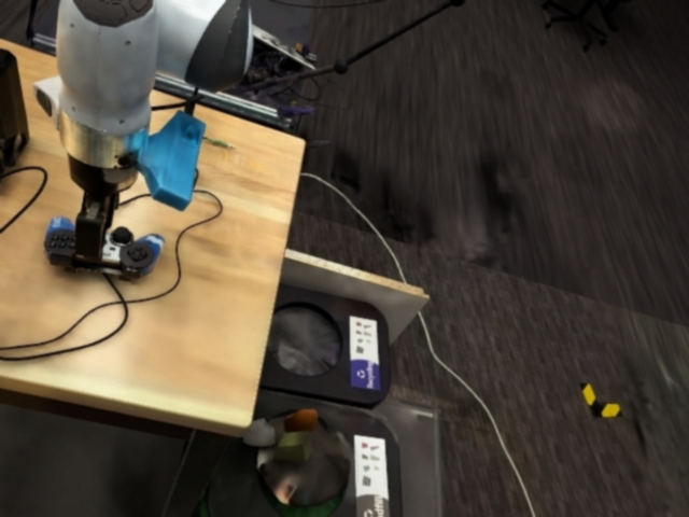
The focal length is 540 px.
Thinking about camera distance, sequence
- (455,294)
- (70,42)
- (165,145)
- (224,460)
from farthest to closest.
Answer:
(455,294) → (224,460) → (165,145) → (70,42)

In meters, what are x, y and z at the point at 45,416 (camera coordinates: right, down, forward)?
(-0.833, 0.440, 1.512)

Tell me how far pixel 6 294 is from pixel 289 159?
0.52 m

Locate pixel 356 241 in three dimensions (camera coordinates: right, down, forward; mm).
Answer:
(53, -71, 2315)

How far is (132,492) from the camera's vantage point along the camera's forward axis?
1473 millimetres

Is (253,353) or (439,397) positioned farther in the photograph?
(439,397)

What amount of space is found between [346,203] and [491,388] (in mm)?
996

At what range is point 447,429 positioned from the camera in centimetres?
192.1

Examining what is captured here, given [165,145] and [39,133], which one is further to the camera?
[39,133]

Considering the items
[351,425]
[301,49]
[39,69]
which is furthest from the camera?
[301,49]

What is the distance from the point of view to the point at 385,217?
246.9 cm

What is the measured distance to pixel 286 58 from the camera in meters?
1.35

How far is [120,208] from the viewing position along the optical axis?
0.83m

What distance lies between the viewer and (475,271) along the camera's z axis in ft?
8.05

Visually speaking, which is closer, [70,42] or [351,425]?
[70,42]

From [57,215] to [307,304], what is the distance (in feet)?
2.37

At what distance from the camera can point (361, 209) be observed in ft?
8.02

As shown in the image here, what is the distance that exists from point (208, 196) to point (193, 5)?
1.289 feet

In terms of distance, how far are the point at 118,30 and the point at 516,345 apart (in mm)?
2101

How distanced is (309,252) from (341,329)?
83.8 cm

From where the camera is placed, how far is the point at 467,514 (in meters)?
1.76

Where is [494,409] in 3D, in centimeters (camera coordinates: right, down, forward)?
(56.4, 56.9, 204.0)

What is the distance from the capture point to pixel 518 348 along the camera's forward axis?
2.27m
